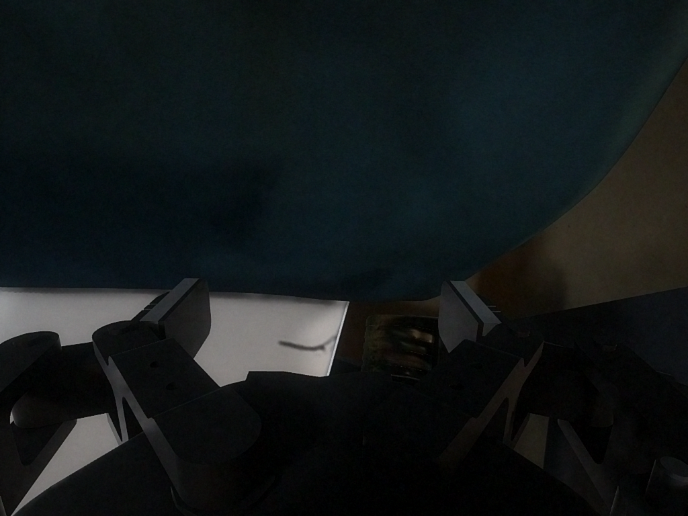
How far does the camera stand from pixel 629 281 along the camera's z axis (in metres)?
1.336

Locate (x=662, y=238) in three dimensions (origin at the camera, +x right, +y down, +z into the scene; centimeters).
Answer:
(116.9, -7.3, 143.5)

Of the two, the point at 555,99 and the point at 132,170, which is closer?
the point at 555,99

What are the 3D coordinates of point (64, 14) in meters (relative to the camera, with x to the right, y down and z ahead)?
(-0.052, -0.045, 0.072)

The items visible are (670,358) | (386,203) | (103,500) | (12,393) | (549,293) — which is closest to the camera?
(103,500)

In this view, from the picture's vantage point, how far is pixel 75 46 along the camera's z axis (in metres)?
0.079

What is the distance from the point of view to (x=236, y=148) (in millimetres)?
114

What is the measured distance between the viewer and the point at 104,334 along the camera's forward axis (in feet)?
0.314

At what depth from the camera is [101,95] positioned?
9.4 cm

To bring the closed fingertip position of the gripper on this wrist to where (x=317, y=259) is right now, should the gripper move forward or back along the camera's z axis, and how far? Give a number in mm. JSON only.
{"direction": "forward", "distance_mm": 26}

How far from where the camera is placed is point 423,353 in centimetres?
49.4

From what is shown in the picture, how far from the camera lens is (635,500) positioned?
0.205ft

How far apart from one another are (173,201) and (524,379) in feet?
0.419

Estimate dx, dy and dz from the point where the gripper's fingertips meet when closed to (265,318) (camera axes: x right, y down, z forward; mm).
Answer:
(-44, 25, 106)

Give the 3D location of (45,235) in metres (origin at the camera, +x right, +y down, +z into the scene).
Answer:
(-0.122, -0.009, 0.160)

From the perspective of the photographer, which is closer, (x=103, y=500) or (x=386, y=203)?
(x=103, y=500)

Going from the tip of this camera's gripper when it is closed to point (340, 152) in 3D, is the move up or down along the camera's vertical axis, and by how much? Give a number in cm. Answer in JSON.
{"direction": "up", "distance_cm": 4.6}

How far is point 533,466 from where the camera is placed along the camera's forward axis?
2.40 inches

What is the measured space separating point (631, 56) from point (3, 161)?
163 mm

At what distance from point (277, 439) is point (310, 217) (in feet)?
0.309

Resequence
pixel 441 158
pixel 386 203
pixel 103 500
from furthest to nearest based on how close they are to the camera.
pixel 386 203 → pixel 441 158 → pixel 103 500

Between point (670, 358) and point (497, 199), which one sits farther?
point (670, 358)

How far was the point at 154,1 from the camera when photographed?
7.3cm

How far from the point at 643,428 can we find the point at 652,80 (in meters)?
0.069

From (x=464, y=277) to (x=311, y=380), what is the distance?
136 mm

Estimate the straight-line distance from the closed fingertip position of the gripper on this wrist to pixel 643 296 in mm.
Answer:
690

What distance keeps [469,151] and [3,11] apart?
10.2cm
